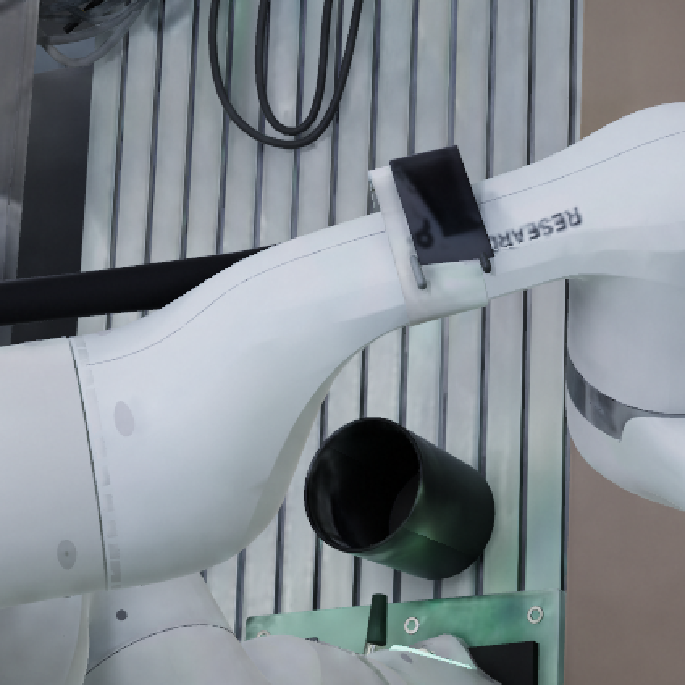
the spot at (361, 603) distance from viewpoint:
2.05 m
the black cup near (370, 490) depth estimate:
2.03 m
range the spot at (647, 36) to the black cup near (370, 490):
0.36 m
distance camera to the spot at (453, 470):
1.97 m
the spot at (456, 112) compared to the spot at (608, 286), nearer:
the spot at (608, 286)
